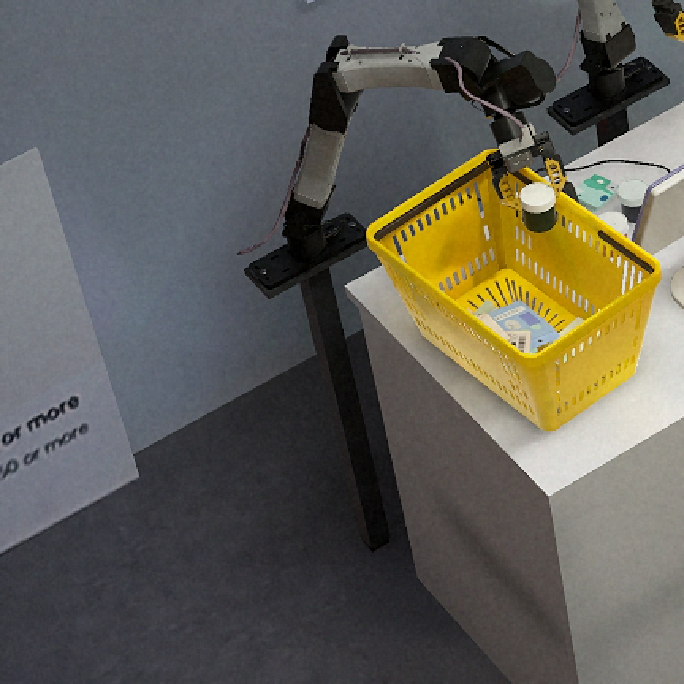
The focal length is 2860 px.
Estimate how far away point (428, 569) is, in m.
5.185
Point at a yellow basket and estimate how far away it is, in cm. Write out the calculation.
Pixel: (591, 268)
Edges: (413, 198), (634, 372)
Size in pixels = √((634 - 413)² + (372 - 198)²) = 281 px
Physical size ≈ 45.2 cm
Distance = focal length · physical size / size in pixels = 2860 · 45.2 / 281 = 460.0 cm
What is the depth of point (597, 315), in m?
4.338
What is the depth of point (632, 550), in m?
4.609
